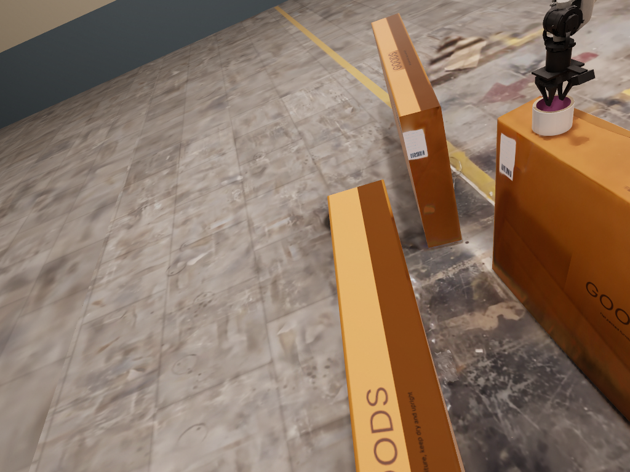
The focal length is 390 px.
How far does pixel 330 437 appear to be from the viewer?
144.0 centimetres

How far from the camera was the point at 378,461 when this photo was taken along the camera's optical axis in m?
0.660

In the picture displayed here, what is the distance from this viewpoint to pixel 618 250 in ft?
3.132

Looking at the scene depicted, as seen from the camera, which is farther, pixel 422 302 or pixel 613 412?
pixel 422 302

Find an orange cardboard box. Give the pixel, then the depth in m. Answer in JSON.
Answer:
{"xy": [387, 383], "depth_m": 0.753}

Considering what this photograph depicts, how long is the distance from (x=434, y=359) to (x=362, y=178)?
137.9 cm

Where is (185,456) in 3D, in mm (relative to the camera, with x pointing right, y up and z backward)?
(-525, -894, -1574)

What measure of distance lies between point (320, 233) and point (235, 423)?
1.121 metres

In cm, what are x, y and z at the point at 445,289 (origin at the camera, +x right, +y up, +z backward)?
(58.7, -23.9, -174.3)

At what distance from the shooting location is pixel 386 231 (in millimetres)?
1061

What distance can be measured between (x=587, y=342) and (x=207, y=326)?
5.452 ft

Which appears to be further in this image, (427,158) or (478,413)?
(427,158)

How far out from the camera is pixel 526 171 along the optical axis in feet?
3.994

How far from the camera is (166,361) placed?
1981 mm

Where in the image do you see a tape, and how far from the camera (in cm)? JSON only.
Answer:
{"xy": [555, 123], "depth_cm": 109.3}

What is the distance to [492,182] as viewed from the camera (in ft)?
7.039

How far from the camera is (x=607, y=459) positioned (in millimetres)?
1137

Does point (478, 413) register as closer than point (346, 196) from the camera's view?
No

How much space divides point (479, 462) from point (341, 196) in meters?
0.952
